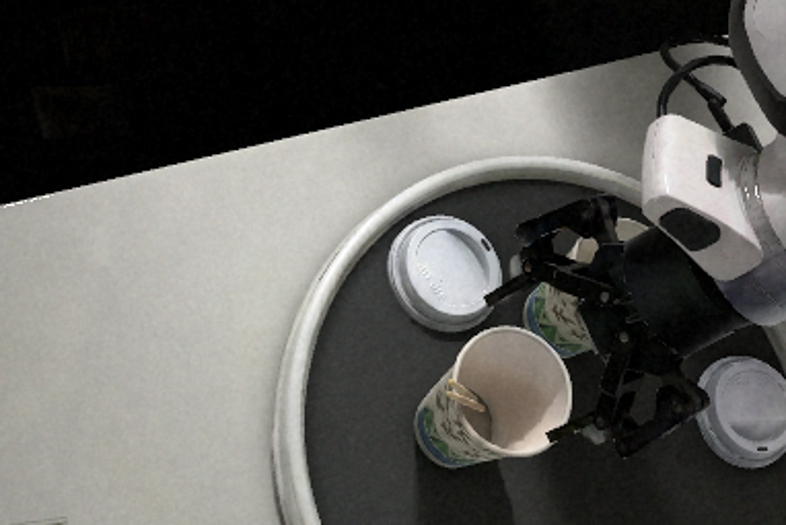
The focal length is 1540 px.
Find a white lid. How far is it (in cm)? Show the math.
Location: (441, 254)
Opposite edges: (388, 273), (502, 273)
Size in the image = 502 - 388 = 114 px
Physical size: about 8.7 cm
Depth = focal length * physical size / size in the image = 1540 * 8.7 / 114 = 117.5 cm
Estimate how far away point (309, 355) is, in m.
1.10
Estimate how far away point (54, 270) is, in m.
1.06
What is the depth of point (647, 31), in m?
2.43
